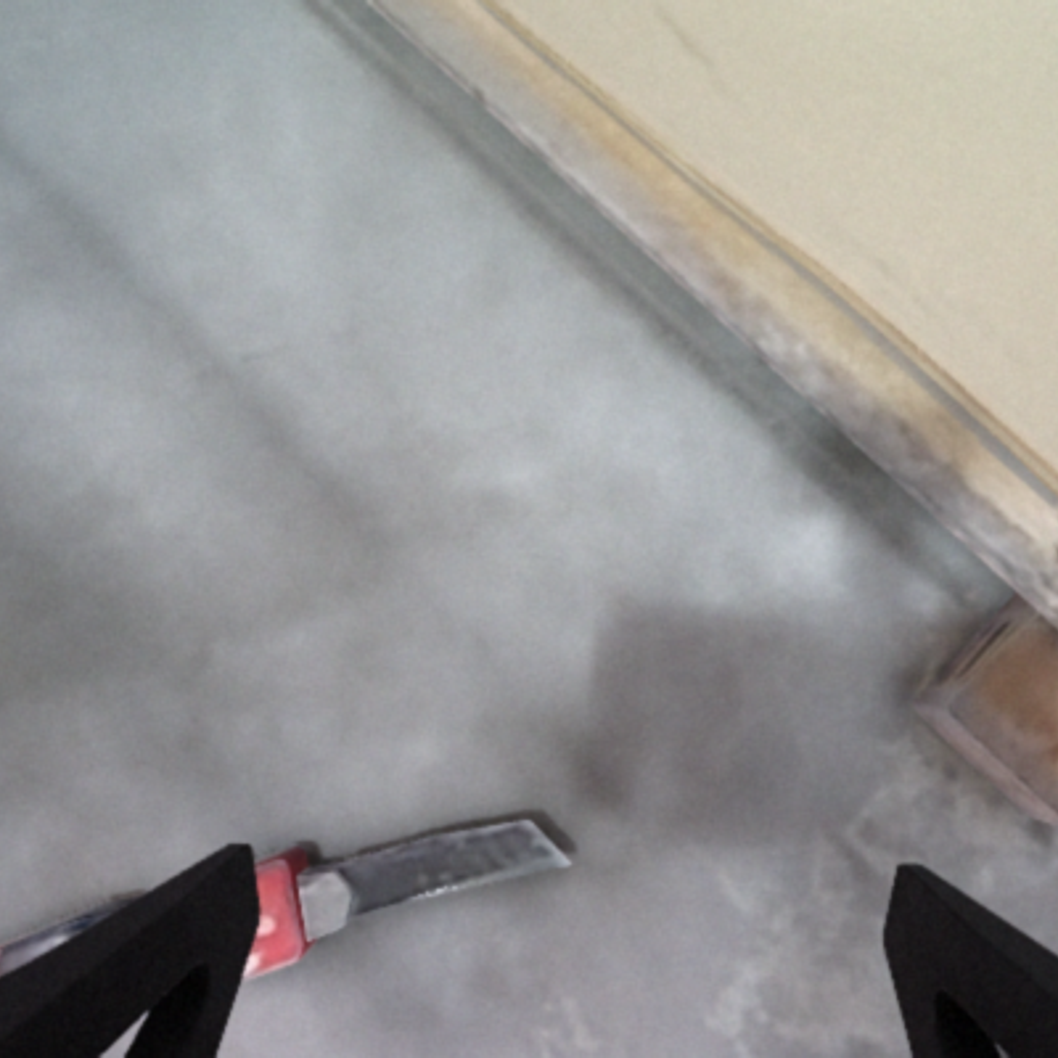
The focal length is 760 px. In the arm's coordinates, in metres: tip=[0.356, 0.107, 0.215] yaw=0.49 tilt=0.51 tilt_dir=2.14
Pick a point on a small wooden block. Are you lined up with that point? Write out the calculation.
Small wooden block: pixel (995, 694)
Where the gripper would land: (592, 752)
Offset right in the image ≈ 0.124 m
Offset up in the image ≈ 0.026 m
Image right, in the arm's axes = (cos(yaw), sin(yaw)) = (cos(0.49), sin(0.49)) = (0.882, 0.471)
Image up, in the arm's axes = (-sin(yaw), cos(yaw)) = (-0.471, 0.882)
Move = offset right · image right + offset up · image up = 0.124 · (0.882, 0.471) + 0.026 · (-0.471, 0.882) = (0.097, 0.081) m
Goal = tip + move = (0.356, 0.107) + (0.097, 0.081) = (0.453, 0.188) m
Distance to move = √(0.097² + 0.081²) = 0.126 m
Lined up (within 0.02 m)? 0.126 ≥ 0.02, so no
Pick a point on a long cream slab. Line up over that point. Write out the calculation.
Long cream slab: pixel (874, 316)
Where the gripper would land: (592, 752)
Offset right in the image ≈ 0.087 m
Offset up in the image ≈ 0.145 m
Image right, in the arm's axes = (cos(yaw), sin(yaw)) = (cos(0.49), sin(0.49)) = (0.882, 0.471)
Image up, in the arm's axes = (-sin(yaw), cos(yaw)) = (-0.471, 0.882)
Move = offset right · image right + offset up · image up = 0.087 · (0.882, 0.471) + 0.145 · (-0.471, 0.882) = (0.008, 0.169) m
Goal = tip + move = (0.356, 0.107) + (0.008, 0.169) = (0.364, 0.276) m
Distance to move = √(0.008² + 0.169²) = 0.169 m
Lined up before moving (within 0.02 m)? 0.169 ≥ 0.02, so no
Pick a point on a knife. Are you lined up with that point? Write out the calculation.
Knife: pixel (350, 890)
Where the gripper would land: (592, 752)
Offset right in the image ≈ -0.080 m
Offset up in the image ≈ -0.047 m
Image right, in the arm's axes = (cos(yaw), sin(yaw)) = (cos(0.49), sin(0.49)) = (0.882, 0.471)
Image up, in the arm's axes = (-sin(yaw), cos(yaw)) = (-0.471, 0.882)
Move = offset right · image right + offset up · image up = -0.080 · (0.882, 0.471) + (-0.047) · (-0.471, 0.882) = (-0.048, -0.079) m
Goal = tip + move = (0.356, 0.107) + (-0.048, -0.079) = (0.308, 0.028) m
Distance to move = √((-0.048)² + (-0.079)²) = 0.092 m
Lined up (within 0.02 m)? 0.092 ≥ 0.02, so no
